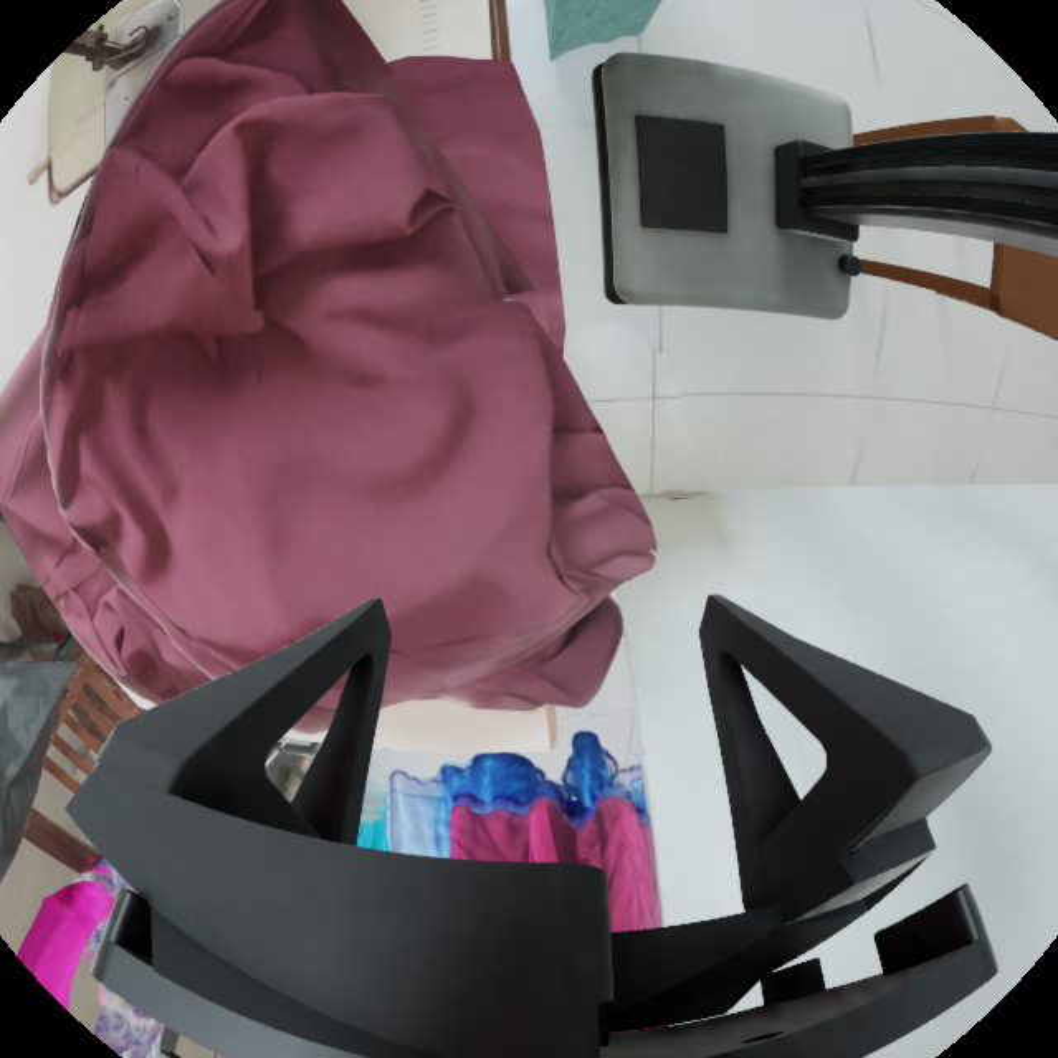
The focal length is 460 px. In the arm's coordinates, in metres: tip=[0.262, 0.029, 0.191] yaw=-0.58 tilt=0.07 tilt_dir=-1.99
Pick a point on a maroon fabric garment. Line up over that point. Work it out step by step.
Maroon fabric garment: at (333, 437)
Going straight down, the gripper lands at: (540, 460)
Error right in the image ≈ -0.084 m
Error up in the image ≈ 0.020 m
Image right, in the arm's axes = (cos(yaw), sin(yaw)) = (cos(-0.58), sin(-0.58)) = (0.836, -0.548)
Image up, in the arm's axes = (-sin(yaw), cos(yaw)) = (0.548, 0.836)
Move = error right * image right + error up * image up = -0.084 * (0.836, -0.548) + 0.020 * (0.548, 0.836) = (-0.059, 0.063) m
New position = tip + move = (0.262, 0.029) + (-0.059, 0.063) = (0.203, 0.092) m
Distance to move = sqrt((-0.059)^2 + 0.063^2) = 0.086 m
Lined up before moving (within 0.02 m)? 0.086 >= 0.02, so no
